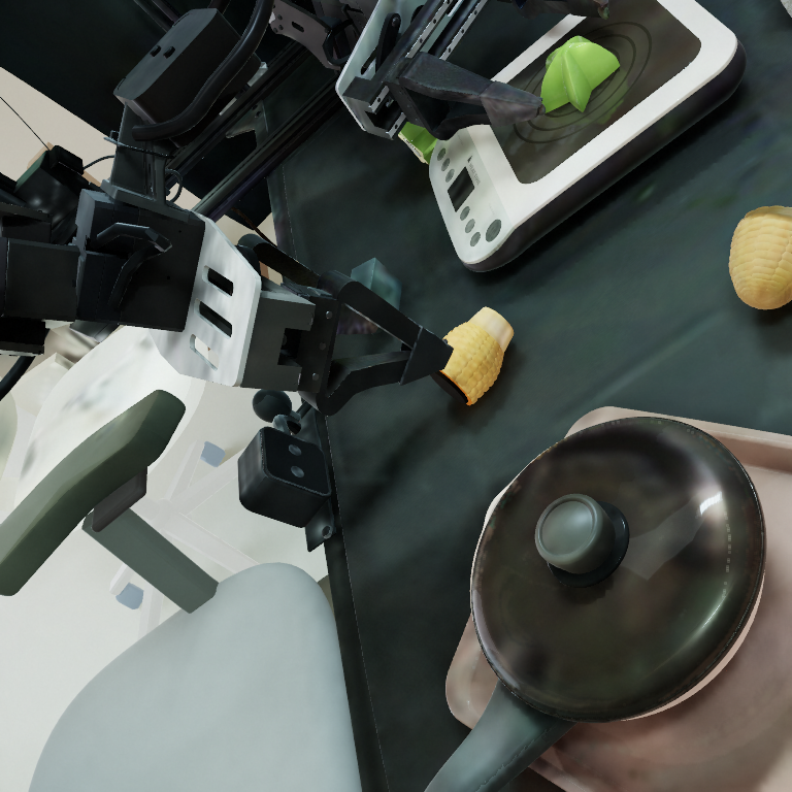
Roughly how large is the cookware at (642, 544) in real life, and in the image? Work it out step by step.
Real span ≈ 11.3 cm
Opposite edges: (503, 684), (733, 454)
Apparent span = √((733 − 503)² + (684 − 454)²) = 325 px
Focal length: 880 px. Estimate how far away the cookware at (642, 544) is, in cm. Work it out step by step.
Distance = focal length × real span / apparent span = 880 × 11.3 / 325 = 30.6 cm
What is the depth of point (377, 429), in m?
0.510
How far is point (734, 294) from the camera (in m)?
0.392
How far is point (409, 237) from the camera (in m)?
0.601
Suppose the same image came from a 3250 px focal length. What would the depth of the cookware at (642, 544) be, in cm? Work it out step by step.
Distance = focal length × real span / apparent span = 3250 × 11.3 / 325 = 113.0 cm
